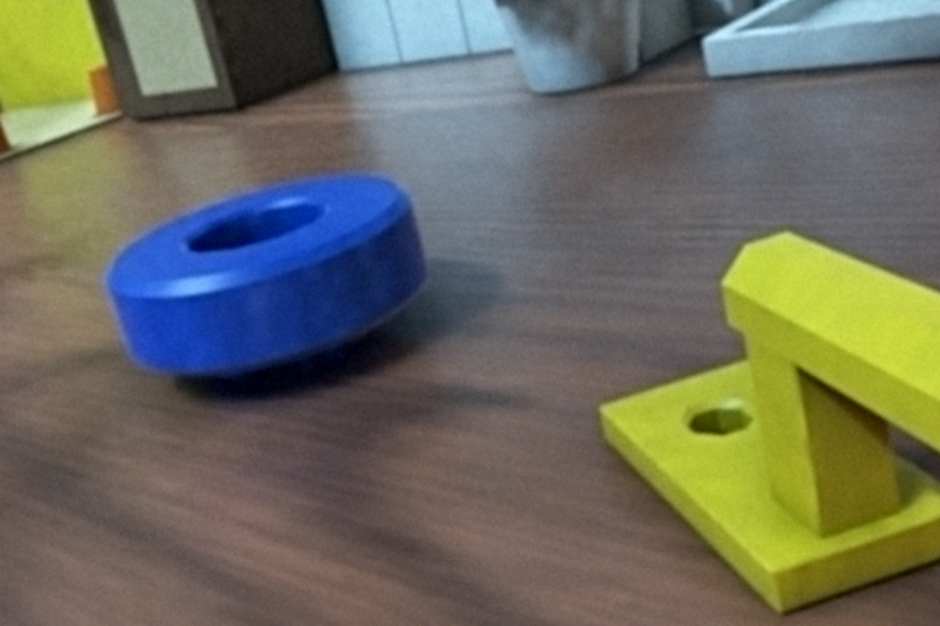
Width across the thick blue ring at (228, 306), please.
Approximately 2.2 inches.
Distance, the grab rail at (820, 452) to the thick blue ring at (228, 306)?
Close to 3.9 inches.
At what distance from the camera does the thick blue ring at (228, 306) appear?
That's 7.1 inches.
